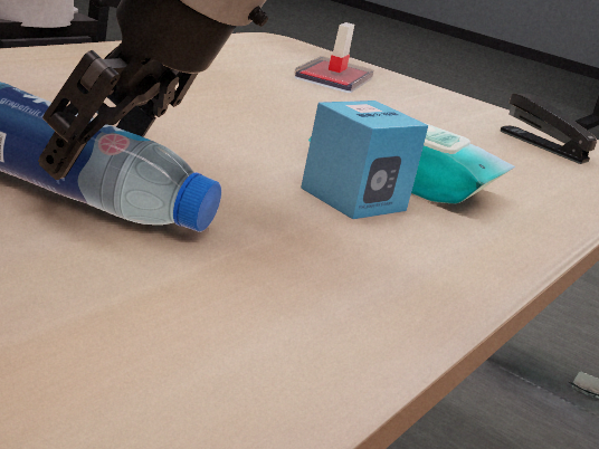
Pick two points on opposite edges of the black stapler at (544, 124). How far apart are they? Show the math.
Real span ≈ 11.9 cm
Endpoints: (509, 110), (595, 146)
Span in the image = √((595 - 509)² + (146 - 110)²) = 93 px
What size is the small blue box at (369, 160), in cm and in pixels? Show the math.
Real span ≈ 9.7 cm
Endpoints: (309, 146), (416, 172)
Span in the image = √((416 - 309)² + (172 - 146)²) = 110 px
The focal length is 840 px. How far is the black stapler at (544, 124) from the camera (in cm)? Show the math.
Depth = focal length · real span / span in the image = 840 · 11.9 / 93 = 107.5 cm
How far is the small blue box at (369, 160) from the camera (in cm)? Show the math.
Depth = focal length · real span / span in the image = 840 · 9.7 / 110 = 74.1 cm
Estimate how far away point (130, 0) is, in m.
0.553
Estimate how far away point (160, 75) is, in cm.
60.1
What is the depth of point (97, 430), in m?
0.401
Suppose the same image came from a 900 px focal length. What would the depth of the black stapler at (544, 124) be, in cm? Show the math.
Depth = focal length · real span / span in the image = 900 · 11.9 / 93 = 115.2 cm
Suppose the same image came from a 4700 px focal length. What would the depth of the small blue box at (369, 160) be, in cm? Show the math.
Depth = focal length · real span / span in the image = 4700 · 9.7 / 110 = 414.5 cm
